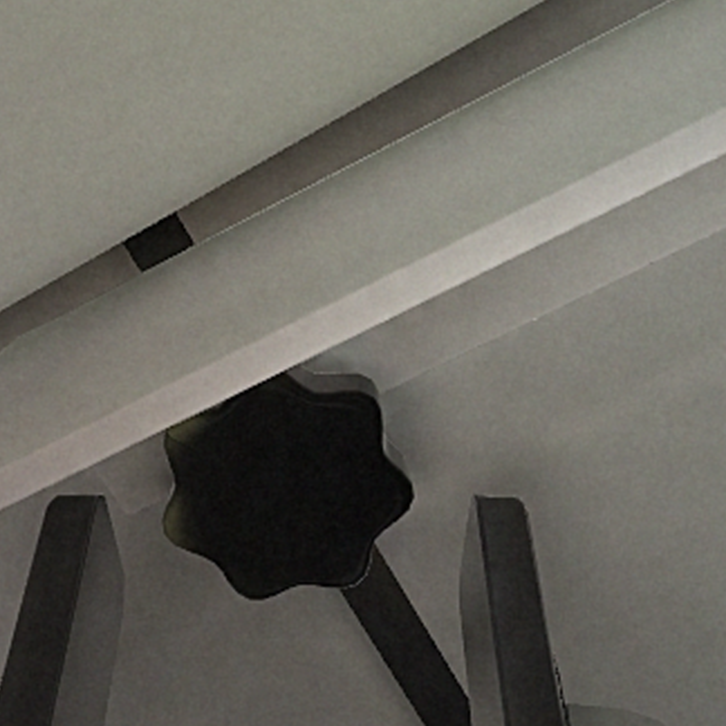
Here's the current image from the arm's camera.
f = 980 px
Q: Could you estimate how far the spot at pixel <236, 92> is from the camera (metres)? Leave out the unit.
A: 0.107
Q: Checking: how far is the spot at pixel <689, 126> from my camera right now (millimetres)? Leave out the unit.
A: 65
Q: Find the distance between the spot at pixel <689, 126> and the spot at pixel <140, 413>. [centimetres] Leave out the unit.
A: 4.2
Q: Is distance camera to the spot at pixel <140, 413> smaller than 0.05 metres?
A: Nope
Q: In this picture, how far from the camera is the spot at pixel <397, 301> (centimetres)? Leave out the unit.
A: 6.8
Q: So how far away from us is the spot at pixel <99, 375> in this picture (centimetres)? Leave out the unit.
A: 8.4
